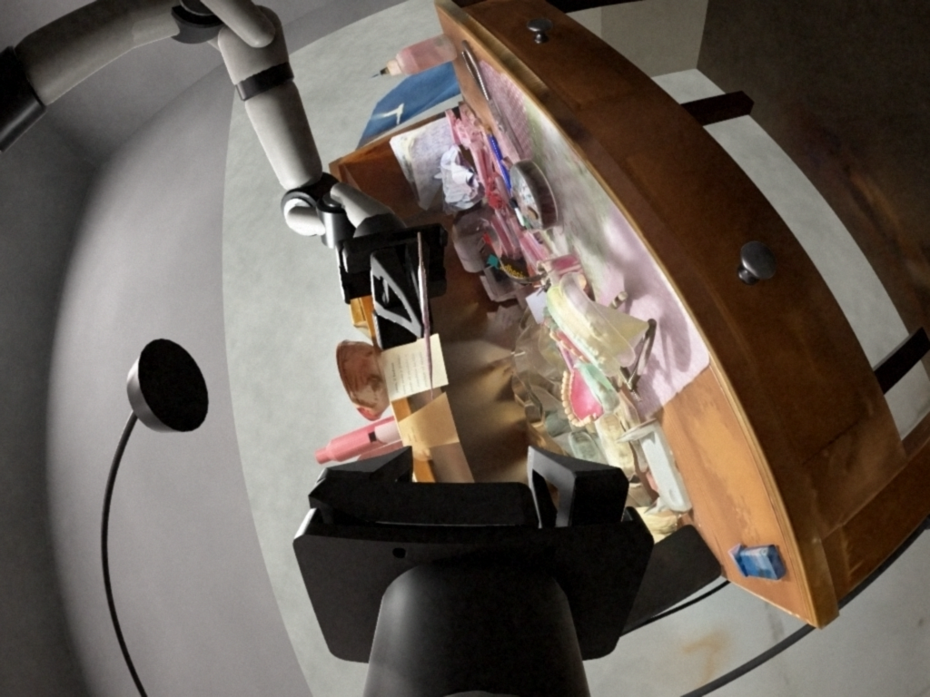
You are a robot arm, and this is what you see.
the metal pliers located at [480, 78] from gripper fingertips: 44.8 centimetres
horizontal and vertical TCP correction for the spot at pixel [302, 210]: 18.1 centimetres to the left, 14.8 centimetres up
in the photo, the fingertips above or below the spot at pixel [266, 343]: below
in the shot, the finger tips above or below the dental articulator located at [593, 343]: below
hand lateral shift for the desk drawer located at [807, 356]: 22.6 centimetres to the right
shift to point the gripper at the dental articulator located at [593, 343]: 8.5 centimetres to the right, 4.0 centimetres up
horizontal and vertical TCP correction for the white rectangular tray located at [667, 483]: 20.9 centimetres to the right, 12.7 centimetres down
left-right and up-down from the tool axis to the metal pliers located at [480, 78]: 1.7 centimetres to the right, 31.6 centimetres up
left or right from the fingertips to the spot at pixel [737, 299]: right
